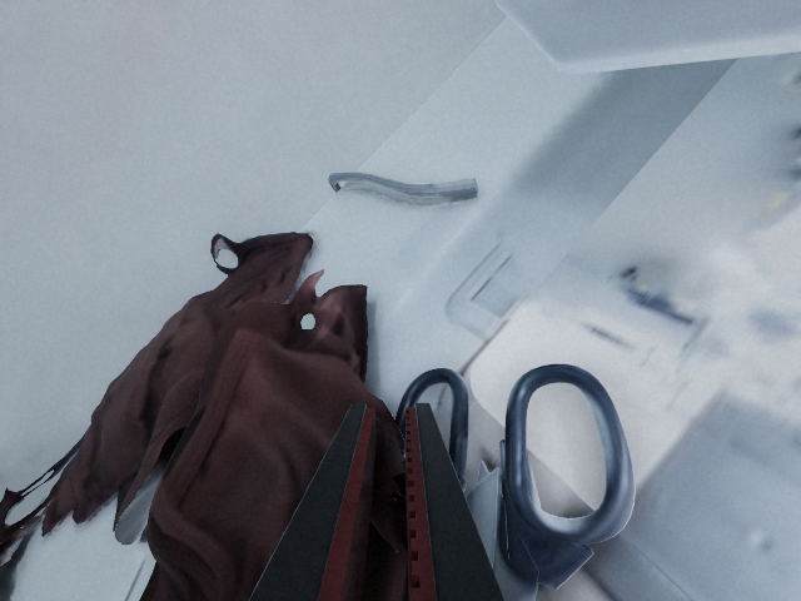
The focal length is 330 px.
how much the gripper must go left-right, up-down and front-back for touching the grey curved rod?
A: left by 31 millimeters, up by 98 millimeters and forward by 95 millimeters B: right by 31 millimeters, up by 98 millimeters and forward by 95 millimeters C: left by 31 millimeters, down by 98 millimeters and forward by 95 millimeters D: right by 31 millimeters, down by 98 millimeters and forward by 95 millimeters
B
